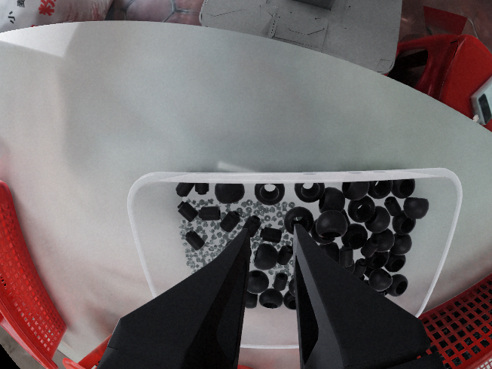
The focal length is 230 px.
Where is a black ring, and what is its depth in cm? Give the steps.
Position in the image: (261, 197)
Edges: (254, 194), (284, 194)
Size in pixels = 284 − 254 = 30 px
Actual size ≈ 1.7 cm
Distance from the camera = focal length × actual size ÷ size in pixels = 230 × 1.7 ÷ 30 = 13.0 cm
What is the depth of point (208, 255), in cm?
14.5
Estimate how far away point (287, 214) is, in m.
0.13
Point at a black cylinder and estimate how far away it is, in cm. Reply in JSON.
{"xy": [274, 234], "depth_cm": 13.0}
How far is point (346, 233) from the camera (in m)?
0.13
